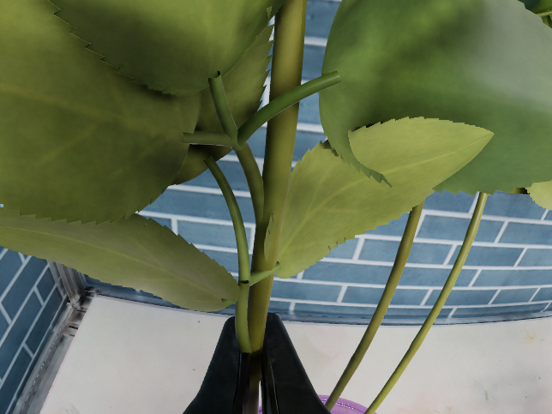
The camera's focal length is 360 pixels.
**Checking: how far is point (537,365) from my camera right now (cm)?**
40.6 cm

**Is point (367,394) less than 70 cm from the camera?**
yes

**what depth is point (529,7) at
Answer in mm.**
103 mm

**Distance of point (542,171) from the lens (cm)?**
6.9 cm

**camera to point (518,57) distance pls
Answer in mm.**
64 mm

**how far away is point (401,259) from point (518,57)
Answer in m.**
0.080 m

